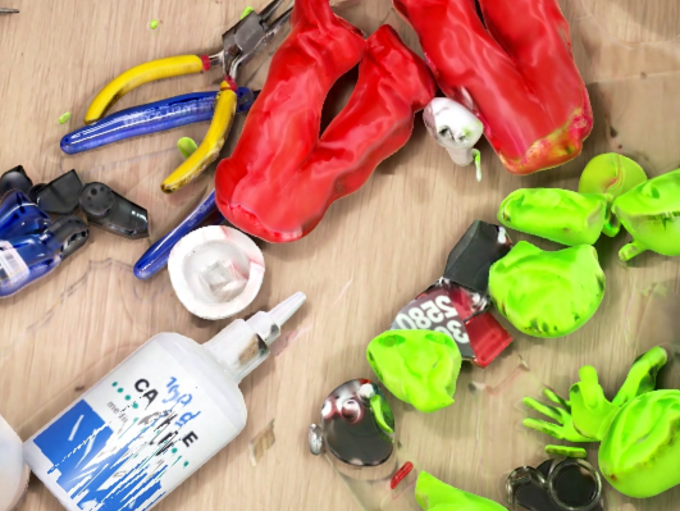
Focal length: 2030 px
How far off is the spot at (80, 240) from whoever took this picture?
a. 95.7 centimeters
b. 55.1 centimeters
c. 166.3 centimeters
a. 95.7 centimeters
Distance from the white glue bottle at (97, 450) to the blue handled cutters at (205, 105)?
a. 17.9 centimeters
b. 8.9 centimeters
a. 17.9 centimeters
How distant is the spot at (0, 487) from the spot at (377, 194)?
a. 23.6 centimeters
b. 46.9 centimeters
a. 23.6 centimeters
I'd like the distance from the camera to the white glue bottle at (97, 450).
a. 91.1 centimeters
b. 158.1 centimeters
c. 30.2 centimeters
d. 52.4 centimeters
a. 91.1 centimeters
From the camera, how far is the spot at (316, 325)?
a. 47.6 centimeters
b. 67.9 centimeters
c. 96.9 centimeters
c. 96.9 centimeters
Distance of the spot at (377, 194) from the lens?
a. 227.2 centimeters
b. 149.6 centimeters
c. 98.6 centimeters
c. 98.6 centimeters
